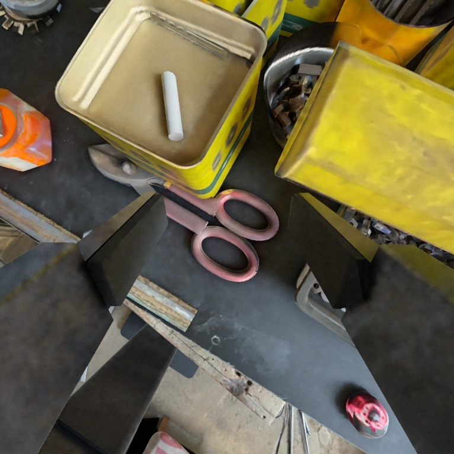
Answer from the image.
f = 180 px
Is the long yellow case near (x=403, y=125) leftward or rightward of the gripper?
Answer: right
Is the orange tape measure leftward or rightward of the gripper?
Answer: left
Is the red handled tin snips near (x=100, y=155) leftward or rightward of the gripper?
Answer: left
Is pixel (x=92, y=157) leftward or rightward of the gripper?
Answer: left
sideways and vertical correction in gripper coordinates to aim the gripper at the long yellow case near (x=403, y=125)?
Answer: right by 0.104 m, up by 0.031 m
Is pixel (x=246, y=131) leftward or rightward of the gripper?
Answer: right
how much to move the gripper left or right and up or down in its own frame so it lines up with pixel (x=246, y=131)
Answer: right by 0.025 m, up by 0.023 m
